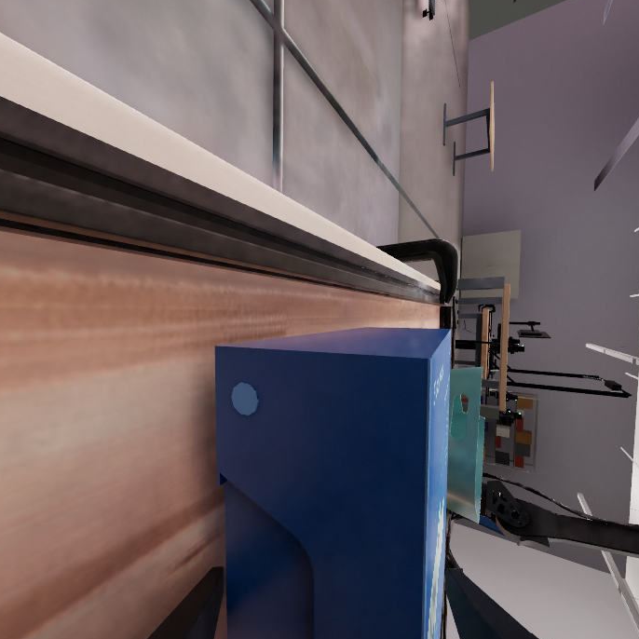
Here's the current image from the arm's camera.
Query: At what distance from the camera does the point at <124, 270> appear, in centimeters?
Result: 8.9 centimeters
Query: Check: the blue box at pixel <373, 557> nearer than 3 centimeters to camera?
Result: no
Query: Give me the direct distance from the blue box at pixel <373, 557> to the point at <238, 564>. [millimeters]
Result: 51 millimeters
